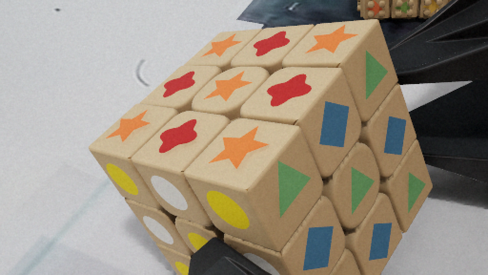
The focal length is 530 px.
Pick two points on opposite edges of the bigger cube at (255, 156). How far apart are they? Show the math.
Real size ≈ 13.0 cm
Endpoints: (103, 169), (419, 143)
Size in pixels = √((419 - 103)² + (169 - 143)²) = 317 px
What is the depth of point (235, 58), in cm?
22.5
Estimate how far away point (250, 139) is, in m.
0.171
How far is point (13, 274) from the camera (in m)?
0.280
